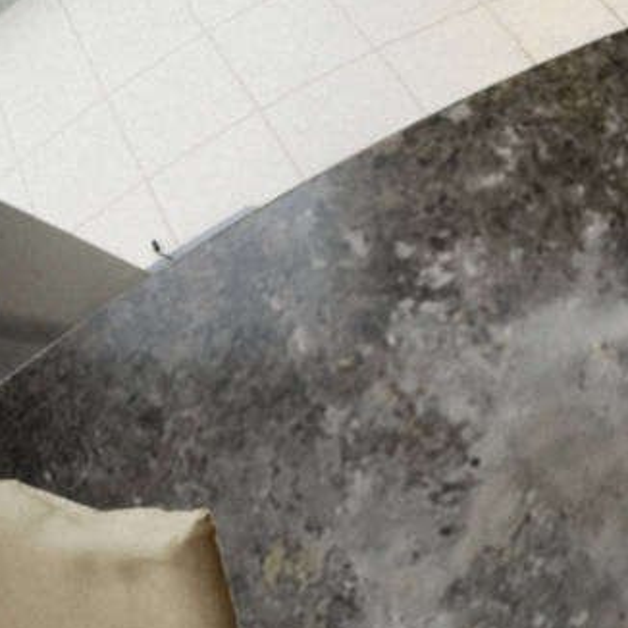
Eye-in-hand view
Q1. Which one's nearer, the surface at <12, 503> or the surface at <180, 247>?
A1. In the comparison between the surface at <12, 503> and the surface at <180, 247>, the closer to the camera is the surface at <12, 503>.

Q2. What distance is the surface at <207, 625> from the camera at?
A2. The surface at <207, 625> has a depth from the camera of 6.0 inches.

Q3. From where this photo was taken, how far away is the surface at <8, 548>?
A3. The z-distance from the camera to the surface at <8, 548> is 6.6 inches.

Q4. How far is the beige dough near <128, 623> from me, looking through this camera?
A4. The camera depth at the beige dough near <128, 623> is 6.1 inches.

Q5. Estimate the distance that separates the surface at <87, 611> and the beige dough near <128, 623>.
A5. The straight-line distance between the surface at <87, 611> and the beige dough near <128, 623> is 0.7 inches.

